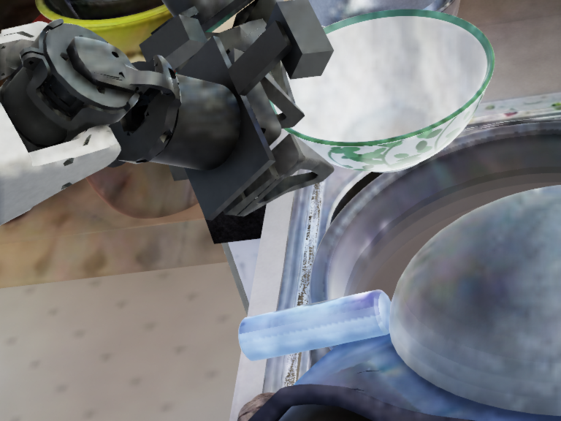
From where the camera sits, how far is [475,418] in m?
0.490

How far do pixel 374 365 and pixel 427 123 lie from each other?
59.5 centimetres

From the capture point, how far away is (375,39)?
113.5 cm

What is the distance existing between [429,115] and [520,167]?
156mm

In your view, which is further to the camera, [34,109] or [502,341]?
[34,109]

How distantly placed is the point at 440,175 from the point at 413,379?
0.716 metres

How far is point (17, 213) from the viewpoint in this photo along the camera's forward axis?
0.760 m

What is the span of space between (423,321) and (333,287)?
611 millimetres

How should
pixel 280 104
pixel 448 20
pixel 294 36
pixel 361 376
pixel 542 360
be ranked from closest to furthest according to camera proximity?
pixel 542 360 → pixel 361 376 → pixel 294 36 → pixel 280 104 → pixel 448 20

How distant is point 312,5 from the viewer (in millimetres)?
1372

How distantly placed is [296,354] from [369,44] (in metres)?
0.277

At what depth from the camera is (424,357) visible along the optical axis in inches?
20.00

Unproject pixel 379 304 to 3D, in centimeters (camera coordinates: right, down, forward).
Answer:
(4.2, 3.9, 55.6)

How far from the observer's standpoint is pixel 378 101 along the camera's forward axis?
1.132 m

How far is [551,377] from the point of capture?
0.474m

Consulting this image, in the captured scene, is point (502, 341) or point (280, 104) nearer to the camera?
point (502, 341)

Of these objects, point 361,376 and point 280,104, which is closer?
point 361,376

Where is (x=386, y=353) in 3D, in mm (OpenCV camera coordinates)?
(43, 58, 535)

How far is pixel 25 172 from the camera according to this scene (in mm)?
719

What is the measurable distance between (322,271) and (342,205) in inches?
4.29

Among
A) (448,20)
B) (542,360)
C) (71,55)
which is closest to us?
(542,360)

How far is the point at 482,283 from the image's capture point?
501 mm

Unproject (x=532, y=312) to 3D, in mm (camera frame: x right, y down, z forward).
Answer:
(92, 37, 484)
